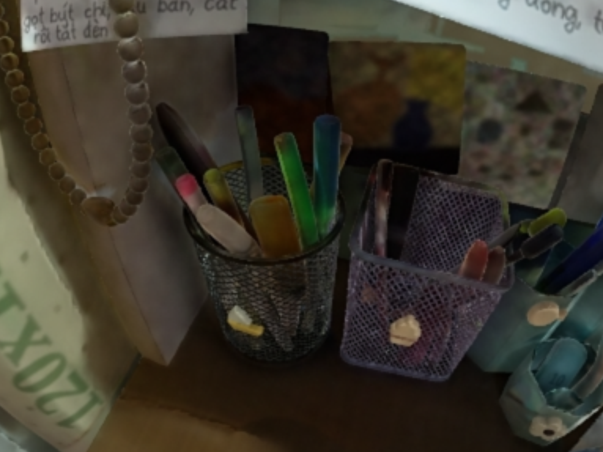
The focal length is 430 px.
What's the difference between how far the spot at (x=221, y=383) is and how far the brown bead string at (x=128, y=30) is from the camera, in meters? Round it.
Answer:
0.15 m
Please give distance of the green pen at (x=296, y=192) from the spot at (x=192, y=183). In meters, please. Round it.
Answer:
0.05 m
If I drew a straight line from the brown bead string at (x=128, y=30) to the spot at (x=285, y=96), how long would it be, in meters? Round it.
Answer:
0.16 m
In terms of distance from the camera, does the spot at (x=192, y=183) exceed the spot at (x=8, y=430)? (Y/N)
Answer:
N
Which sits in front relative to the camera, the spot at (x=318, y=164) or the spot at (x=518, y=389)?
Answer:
The spot at (x=318, y=164)
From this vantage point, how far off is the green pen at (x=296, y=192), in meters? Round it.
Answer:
0.19 m
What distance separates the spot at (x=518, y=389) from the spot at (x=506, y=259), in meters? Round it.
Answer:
0.09 m
